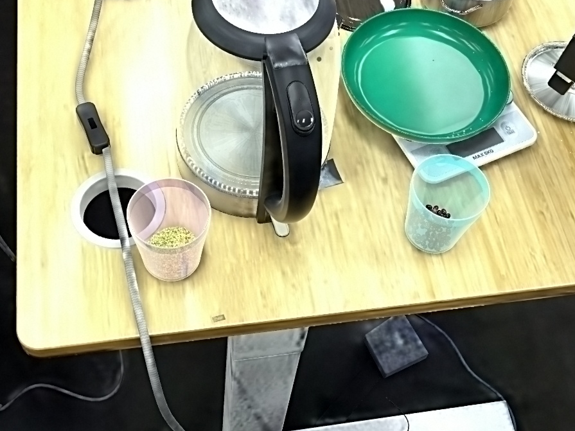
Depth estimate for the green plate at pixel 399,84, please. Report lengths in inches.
Approximately 37.2 inches

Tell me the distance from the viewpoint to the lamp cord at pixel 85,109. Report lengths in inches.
Approximately 35.7 inches

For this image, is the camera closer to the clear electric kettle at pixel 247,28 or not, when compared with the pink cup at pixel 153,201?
Yes

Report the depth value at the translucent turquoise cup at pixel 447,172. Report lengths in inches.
Approximately 33.6 inches

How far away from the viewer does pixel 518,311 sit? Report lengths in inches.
Approximately 68.7 inches

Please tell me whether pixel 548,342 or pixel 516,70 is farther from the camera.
Pixel 548,342

